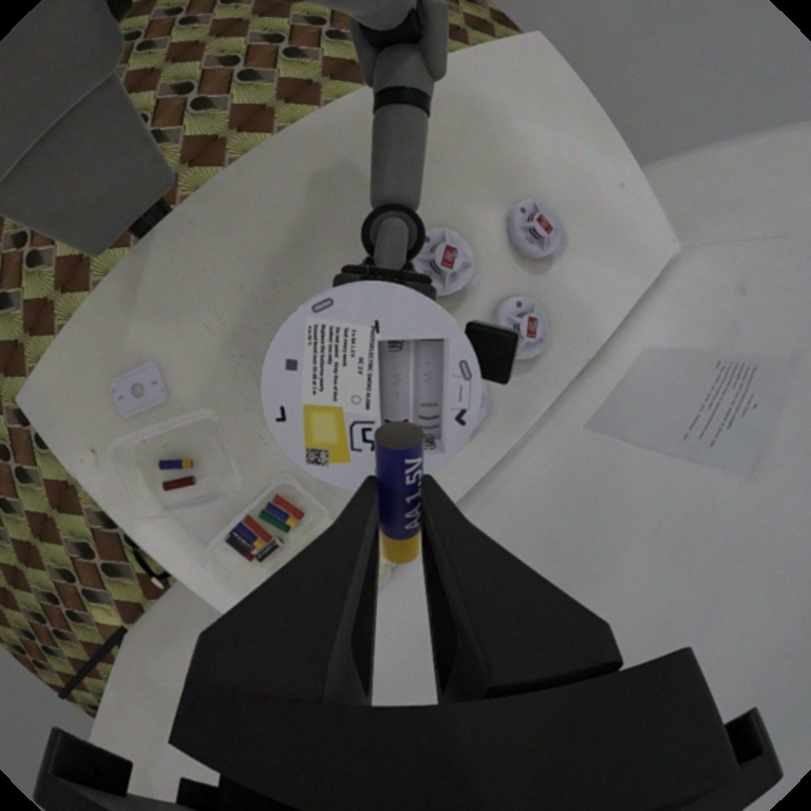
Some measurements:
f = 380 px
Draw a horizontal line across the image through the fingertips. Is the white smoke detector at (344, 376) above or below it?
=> above
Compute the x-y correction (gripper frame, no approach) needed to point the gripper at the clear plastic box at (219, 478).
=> 24.5 centimetres left; 23.7 centimetres down
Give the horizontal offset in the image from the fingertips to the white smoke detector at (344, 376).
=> 2.2 centimetres left
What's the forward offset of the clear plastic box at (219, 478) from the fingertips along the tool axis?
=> 27.5 centimetres
